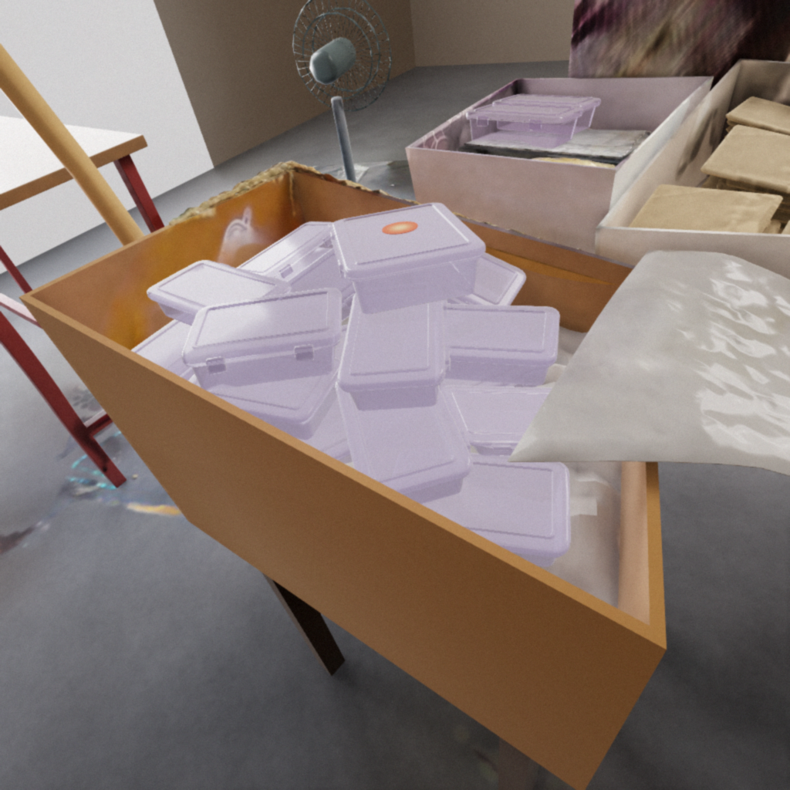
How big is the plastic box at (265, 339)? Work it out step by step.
True size ≈ 11.0 cm
Edge pixels: (182, 351), (341, 329)
Size in the image = sqrt((341 - 182)^2 + (351 - 329)^2) = 161 px
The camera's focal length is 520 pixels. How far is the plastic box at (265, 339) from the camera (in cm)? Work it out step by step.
Distance = focal length * true size / size in the image = 520 * 11.0 / 161 = 35.5 cm
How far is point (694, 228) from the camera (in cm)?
42.6
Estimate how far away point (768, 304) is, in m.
0.33
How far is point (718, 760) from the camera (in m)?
0.76
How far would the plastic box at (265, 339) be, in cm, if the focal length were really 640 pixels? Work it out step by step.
Distance = focal length * true size / size in the image = 640 * 11.0 / 161 = 43.7 cm
